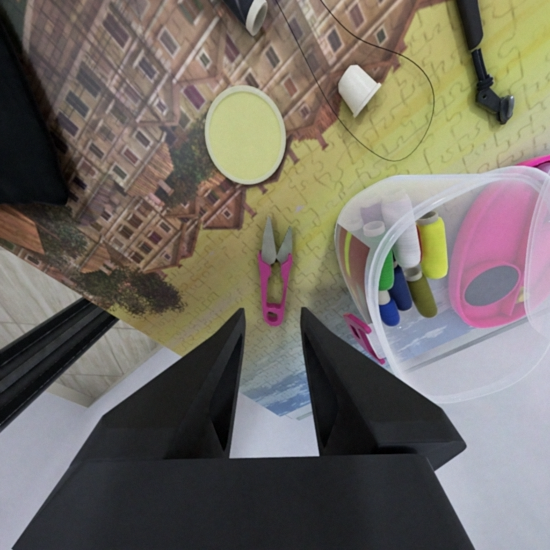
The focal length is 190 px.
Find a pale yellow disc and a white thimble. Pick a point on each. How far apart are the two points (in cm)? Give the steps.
Pale yellow disc: pixel (232, 120), depth ≈ 10.5 cm
White thimble: pixel (353, 86), depth ≈ 9.3 cm
Offset in the image plane ≈ 6.3 cm
Depth offset = 10.5 - 9.3 = 1.2 cm
Straight-line distance = √(offset in the image plane² + depth offset²) = √(6.3² + 1.2²) = 6.4 cm
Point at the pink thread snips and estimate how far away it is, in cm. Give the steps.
Location: (269, 248)
Opposite edges: (260, 271), (289, 270)
Span in the image = √((289 - 260)² + (271 - 270)²) = 29 px
True span ≈ 2.3 cm
Distance from the camera = focal length × true span / span in the image = 190 × 2.3 / 29 = 15.1 cm
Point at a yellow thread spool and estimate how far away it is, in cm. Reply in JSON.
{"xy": [432, 245], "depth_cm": 12.7}
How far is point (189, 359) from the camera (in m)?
0.062
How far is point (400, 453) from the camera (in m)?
0.040
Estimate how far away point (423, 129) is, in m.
0.111
